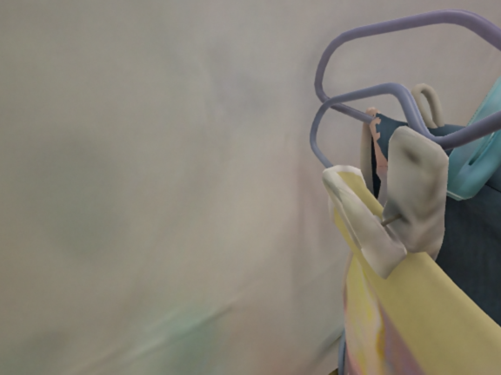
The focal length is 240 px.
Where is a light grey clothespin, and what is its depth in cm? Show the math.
Location: (402, 222)
Endpoints: (349, 234), (447, 175)
Size in the image = √((447 − 349)² + (234 − 175)²) = 114 px
Real size ≈ 3.1 cm
Distance = focal length × real size ÷ size in the image = 240 × 3.1 ÷ 114 = 6.5 cm
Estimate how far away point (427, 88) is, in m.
0.096
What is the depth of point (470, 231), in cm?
10.4
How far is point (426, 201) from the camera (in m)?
0.056
